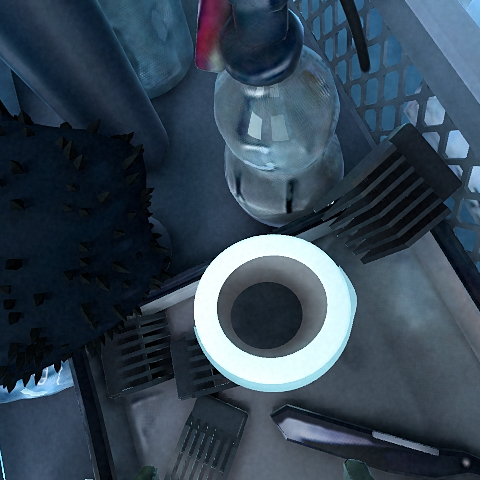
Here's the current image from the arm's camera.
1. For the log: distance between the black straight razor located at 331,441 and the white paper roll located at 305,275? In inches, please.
about 4.2 inches
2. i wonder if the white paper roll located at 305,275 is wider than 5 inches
nope
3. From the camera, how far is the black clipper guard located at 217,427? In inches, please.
about 8.0 inches
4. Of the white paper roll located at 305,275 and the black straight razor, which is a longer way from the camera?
the black straight razor
